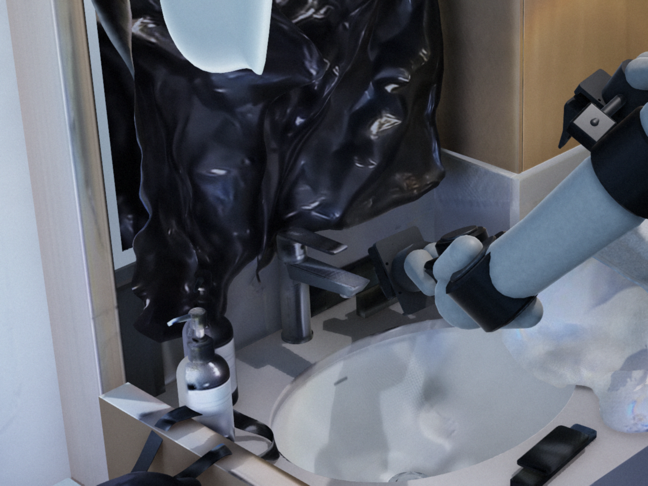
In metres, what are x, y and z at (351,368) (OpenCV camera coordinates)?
(0.035, 0.163, 2.077)

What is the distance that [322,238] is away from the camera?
6.531ft

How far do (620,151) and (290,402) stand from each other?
2.260 ft

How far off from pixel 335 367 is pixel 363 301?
10.2cm

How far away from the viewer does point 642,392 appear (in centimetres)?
183.6

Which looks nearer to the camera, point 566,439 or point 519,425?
point 566,439

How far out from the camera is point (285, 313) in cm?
205.7

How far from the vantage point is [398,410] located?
2110mm

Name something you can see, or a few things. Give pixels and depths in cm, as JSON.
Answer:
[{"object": "chrome tap lever", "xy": [316, 241], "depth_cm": 198.3}, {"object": "black rectangular slab", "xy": [556, 443], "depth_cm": 180.0}]

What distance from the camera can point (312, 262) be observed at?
6.627 ft

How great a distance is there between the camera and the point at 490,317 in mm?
1590

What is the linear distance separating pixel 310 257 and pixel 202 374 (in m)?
0.295

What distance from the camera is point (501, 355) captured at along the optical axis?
6.946ft

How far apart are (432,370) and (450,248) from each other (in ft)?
1.773

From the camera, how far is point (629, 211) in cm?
145.7

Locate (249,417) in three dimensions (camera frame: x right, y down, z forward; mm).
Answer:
(-87, 204, 1871)

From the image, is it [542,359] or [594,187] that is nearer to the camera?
[594,187]

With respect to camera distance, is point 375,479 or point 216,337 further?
point 375,479
